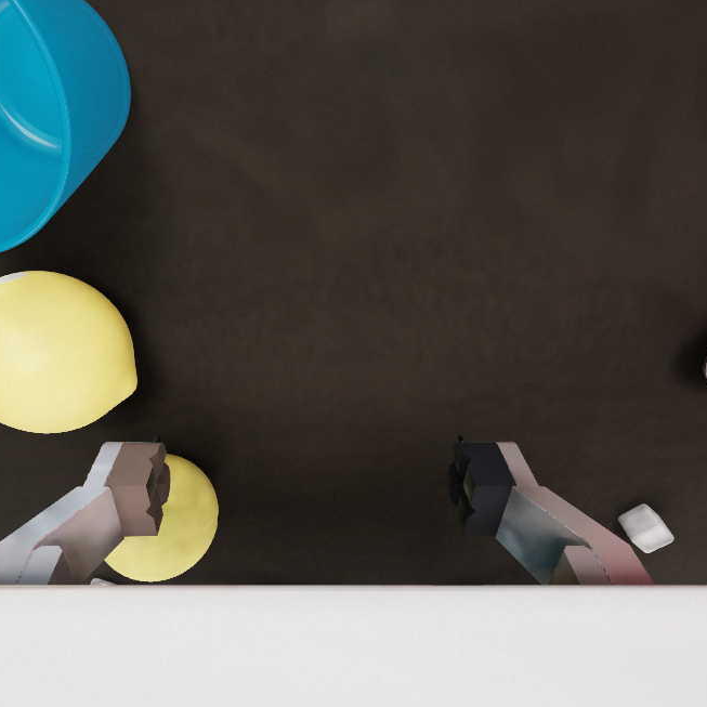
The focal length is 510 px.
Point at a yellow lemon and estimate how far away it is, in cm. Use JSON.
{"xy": [62, 349], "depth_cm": 19.1}
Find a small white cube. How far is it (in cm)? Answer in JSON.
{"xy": [641, 532], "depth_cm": 29.4}
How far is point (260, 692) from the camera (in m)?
0.072
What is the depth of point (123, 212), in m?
0.219
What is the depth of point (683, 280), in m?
0.229
